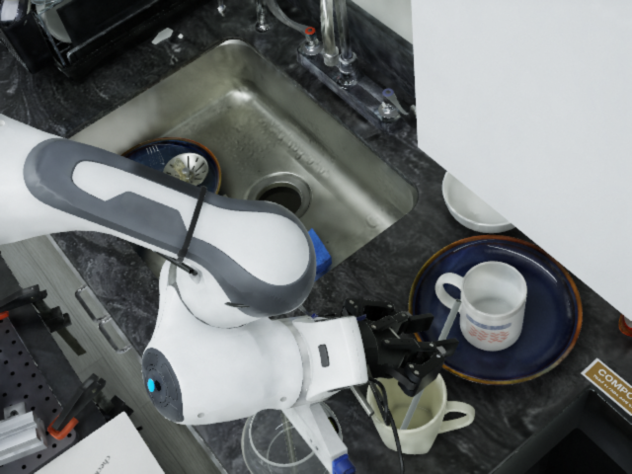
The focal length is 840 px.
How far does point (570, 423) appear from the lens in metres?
1.147

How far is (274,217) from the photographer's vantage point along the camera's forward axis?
0.719m

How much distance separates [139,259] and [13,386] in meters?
0.286

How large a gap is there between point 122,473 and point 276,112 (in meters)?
0.719

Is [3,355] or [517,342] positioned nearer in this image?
[517,342]

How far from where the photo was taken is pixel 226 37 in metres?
1.533

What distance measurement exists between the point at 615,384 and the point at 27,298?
2.990 feet

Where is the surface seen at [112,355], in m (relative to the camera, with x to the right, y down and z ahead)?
(-0.533, 0.311, 2.190)

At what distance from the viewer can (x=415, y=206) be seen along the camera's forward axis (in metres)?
1.264

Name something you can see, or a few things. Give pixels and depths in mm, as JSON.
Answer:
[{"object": "white mug", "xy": [503, 319], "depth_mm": 1031}, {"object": "faucet handle", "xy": [309, 30], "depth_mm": 1417}]

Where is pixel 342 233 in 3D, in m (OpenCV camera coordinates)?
(0.045, -0.006, 1.432)

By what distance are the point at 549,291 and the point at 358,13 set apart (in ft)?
1.827

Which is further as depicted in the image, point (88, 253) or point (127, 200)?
point (88, 253)

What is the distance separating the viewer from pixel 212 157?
60.09 inches

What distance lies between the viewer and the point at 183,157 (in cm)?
152.4

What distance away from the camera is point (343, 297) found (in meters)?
1.191

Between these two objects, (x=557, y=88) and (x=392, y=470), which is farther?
(x=392, y=470)

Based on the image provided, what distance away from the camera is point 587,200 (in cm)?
57.3
